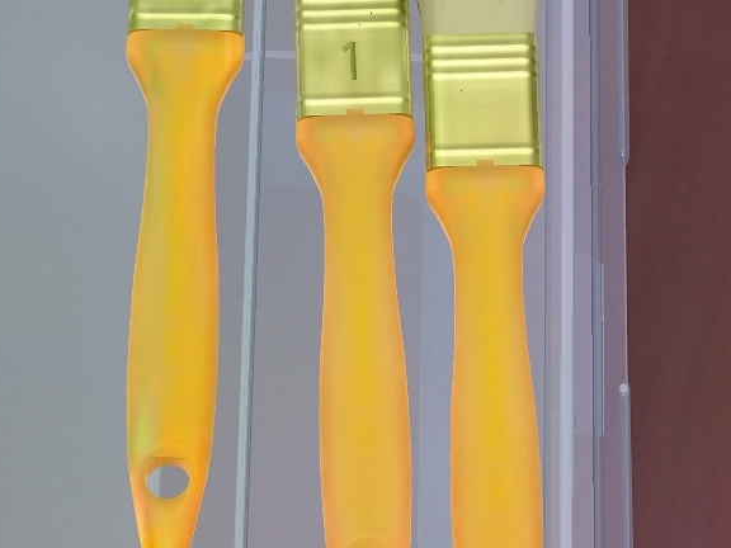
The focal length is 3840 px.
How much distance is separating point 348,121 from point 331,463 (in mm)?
65

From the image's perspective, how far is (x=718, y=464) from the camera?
0.788 m

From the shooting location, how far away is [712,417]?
79.2cm

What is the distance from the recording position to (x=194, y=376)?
0.682m

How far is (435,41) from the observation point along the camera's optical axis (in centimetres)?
70.5

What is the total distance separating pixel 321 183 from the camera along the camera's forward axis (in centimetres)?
69.6

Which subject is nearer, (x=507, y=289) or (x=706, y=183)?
(x=507, y=289)

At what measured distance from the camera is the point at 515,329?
685mm

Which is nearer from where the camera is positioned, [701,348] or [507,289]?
[507,289]

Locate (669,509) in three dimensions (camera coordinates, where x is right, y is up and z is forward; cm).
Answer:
(6.2, -4.8, 78.4)

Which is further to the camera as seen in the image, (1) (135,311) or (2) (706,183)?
(2) (706,183)

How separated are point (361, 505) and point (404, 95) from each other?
0.258ft

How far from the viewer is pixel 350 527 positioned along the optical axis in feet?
2.201

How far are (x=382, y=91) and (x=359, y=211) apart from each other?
0.93 inches

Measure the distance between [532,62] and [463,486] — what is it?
8.2cm

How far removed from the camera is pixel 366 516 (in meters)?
0.671

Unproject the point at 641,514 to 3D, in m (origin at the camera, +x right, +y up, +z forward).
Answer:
(0.056, -0.049, 0.784)
